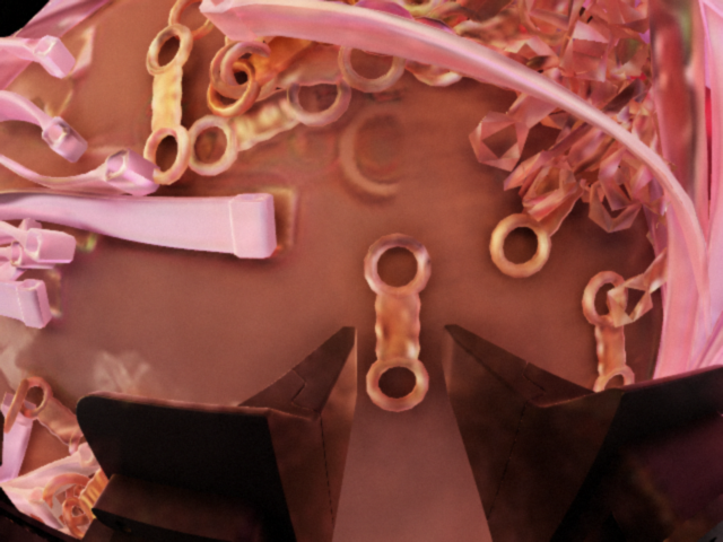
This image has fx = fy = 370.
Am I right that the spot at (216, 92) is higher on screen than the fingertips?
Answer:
Yes.
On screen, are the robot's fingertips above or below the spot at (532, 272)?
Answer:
In the photo, the robot's fingertips are below the spot at (532, 272).
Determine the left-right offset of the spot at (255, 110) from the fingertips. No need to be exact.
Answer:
I'd say 4 cm to the left.
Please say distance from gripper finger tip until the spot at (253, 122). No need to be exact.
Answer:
Looks like 8 cm.
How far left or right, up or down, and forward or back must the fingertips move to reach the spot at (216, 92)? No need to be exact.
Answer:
6 cm to the left, 8 cm up and 2 cm forward.
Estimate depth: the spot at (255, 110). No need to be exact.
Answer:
Close to 11 cm.
